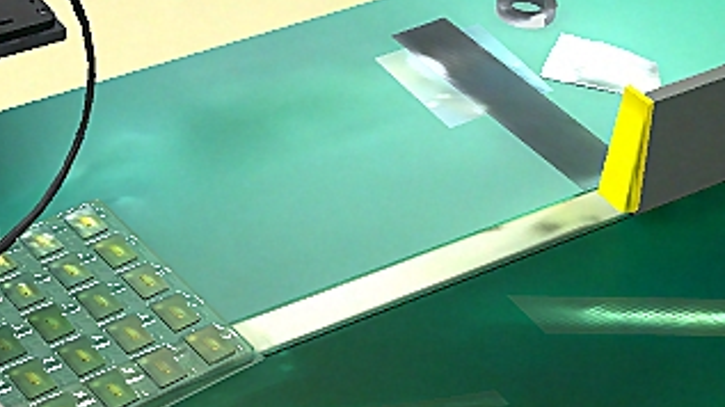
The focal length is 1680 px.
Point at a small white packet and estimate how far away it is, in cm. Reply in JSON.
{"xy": [604, 76], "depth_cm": 143.4}
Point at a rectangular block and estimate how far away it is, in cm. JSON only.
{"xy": [678, 161], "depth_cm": 128.1}
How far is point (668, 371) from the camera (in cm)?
115.6
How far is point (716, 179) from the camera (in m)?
1.32
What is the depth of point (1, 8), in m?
1.49
